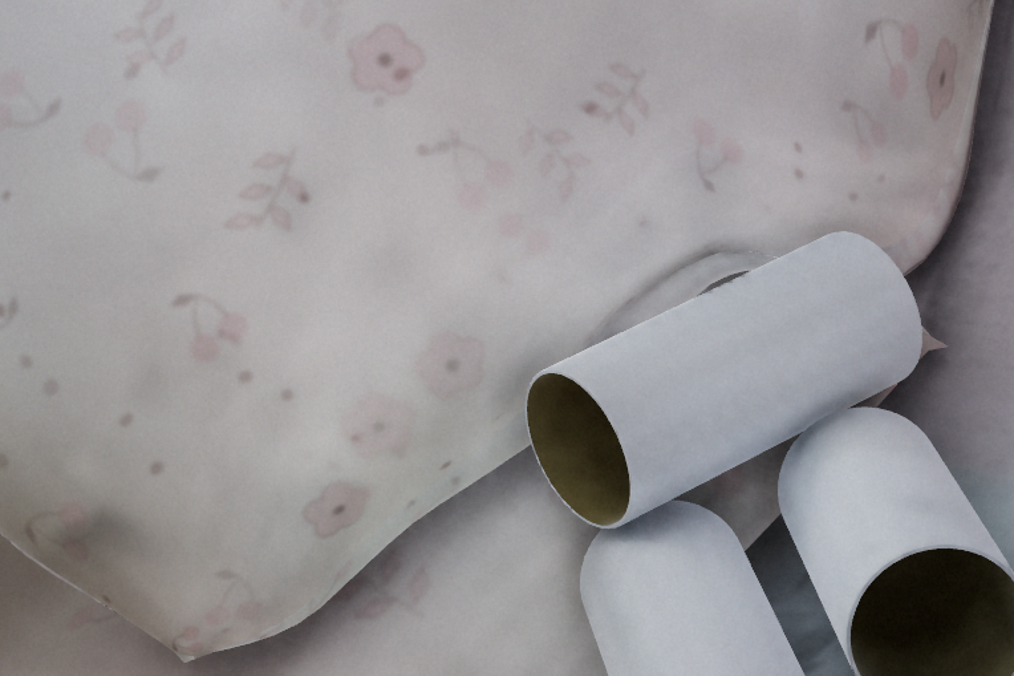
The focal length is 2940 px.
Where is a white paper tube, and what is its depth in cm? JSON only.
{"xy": [872, 535], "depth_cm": 69.0}
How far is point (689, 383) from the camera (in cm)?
73.9
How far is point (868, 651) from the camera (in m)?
0.715
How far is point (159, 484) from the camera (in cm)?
74.9
